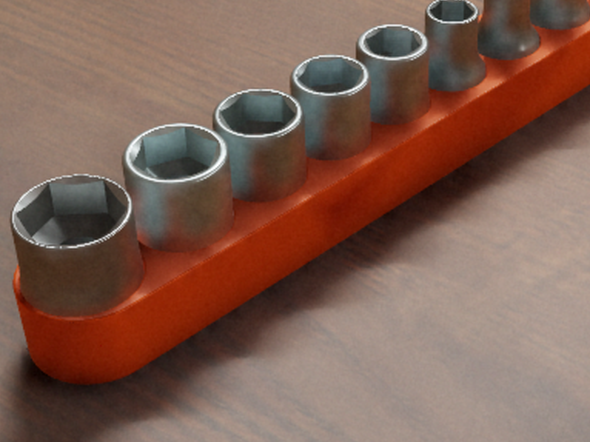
the point at (70, 159) vs the point at (67, 318) closest = The point at (67, 318)
distance from camera to the point at (367, 111) = 19.5 cm
camera range to the point at (273, 362) = 18.2 cm
Euclidean distance the point at (392, 43) to the point at (586, 307) = 4.9 cm
straight-line distance the point at (162, 322) to the point at (273, 362) = 1.6 cm
distance from camera to the point at (586, 307) = 18.8 cm
